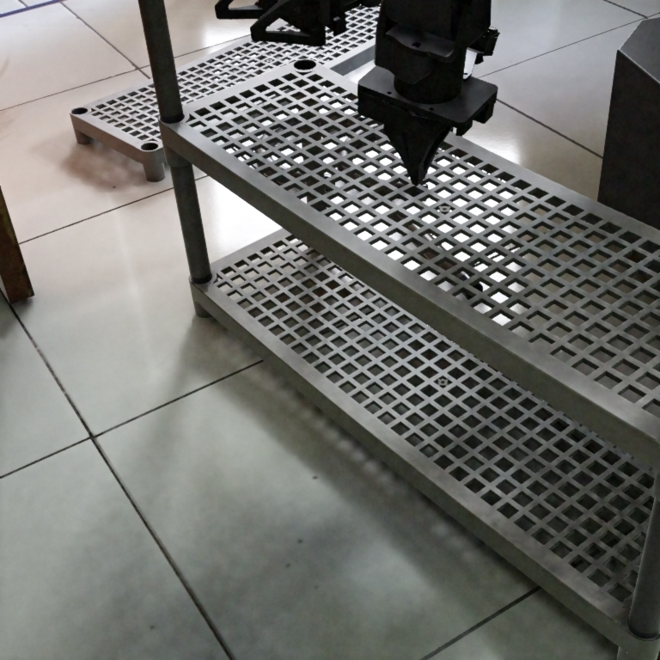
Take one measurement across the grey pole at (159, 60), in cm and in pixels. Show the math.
Physical size ≈ 2.4 cm
Endpoints: (149, 63), (174, 58)
Size in pixels = sqrt((174 - 149)^2 + (63 - 58)^2) = 25 px
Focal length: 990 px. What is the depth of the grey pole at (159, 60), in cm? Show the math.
Distance from the camera = focal length * physical size / size in pixels = 990 * 2.4 / 25 = 95.0 cm
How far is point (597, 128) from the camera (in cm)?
145.8
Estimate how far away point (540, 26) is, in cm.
175.1
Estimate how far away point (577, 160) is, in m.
1.393
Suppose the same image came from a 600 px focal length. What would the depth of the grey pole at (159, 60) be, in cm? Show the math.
Distance from the camera = focal length * physical size / size in pixels = 600 * 2.4 / 25 = 57.6 cm
